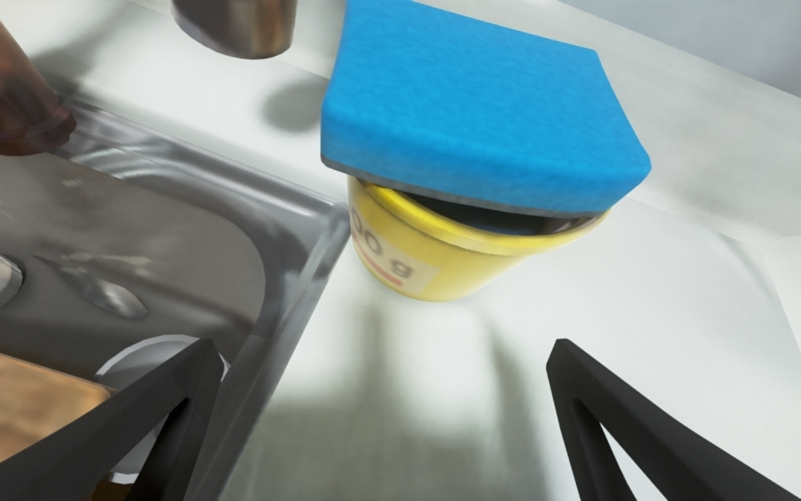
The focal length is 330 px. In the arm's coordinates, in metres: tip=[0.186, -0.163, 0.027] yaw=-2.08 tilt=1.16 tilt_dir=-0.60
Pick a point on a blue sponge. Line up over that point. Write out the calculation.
Blue sponge: pixel (527, 154)
Going straight down, the gripper lands at: (362, 383)
Error right in the picture ~ 0.029 m
Error up in the picture ~ 0.042 m
Picture right, in the arm's axes = (cos(yaw), sin(yaw)) = (cos(-2.08), sin(-2.08)) = (-0.487, -0.873)
Picture up, in the arm's axes = (-sin(yaw), cos(yaw)) = (0.873, -0.487)
Move = error right * picture right + error up * picture up = 0.029 * (-0.487, -0.873) + 0.042 * (0.873, -0.487) = (0.023, -0.046) m
Goal = tip + move = (0.186, -0.163) + (0.023, -0.046) = (0.209, -0.209) m
Length of the move = sqrt(0.023**2 + (-0.046)**2) = 0.051 m
Lined up already (within 0.02 m)? 0.051 >= 0.02, so no
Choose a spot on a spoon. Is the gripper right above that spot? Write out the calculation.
Spoon: pixel (76, 279)
Going straight down, the gripper lands at: (362, 383)
Error right in the picture ~ -0.250 m
Error up in the picture ~ 0.105 m
Picture right, in the arm's axes = (cos(yaw), sin(yaw)) = (cos(-2.08), sin(-2.08)) = (-0.487, -0.873)
Picture up, in the arm's axes = (-sin(yaw), cos(yaw)) = (0.873, -0.487)
Move = error right * picture right + error up * picture up = -0.250 * (-0.487, -0.873) + 0.105 * (0.873, -0.487) = (0.213, 0.167) m
Goal = tip + move = (0.186, -0.163) + (0.213, 0.167) = (0.399, 0.004) m
Length of the move = sqrt(0.213**2 + 0.167**2) = 0.271 m
Lined up (within 0.02 m)? 0.271 >= 0.02, so no
